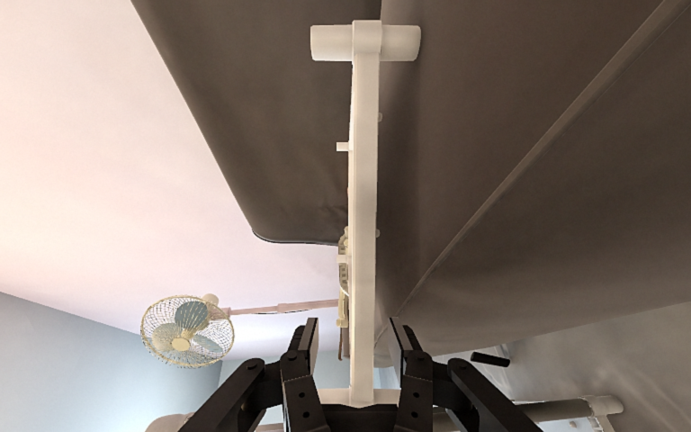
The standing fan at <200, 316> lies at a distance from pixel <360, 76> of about 140 cm.
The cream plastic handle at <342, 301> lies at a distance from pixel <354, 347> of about 75 cm.
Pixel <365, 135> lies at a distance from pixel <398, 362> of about 14 cm.
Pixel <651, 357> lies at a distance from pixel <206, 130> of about 102 cm.
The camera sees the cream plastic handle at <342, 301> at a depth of 91 cm.
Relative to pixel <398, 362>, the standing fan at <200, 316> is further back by 107 cm.
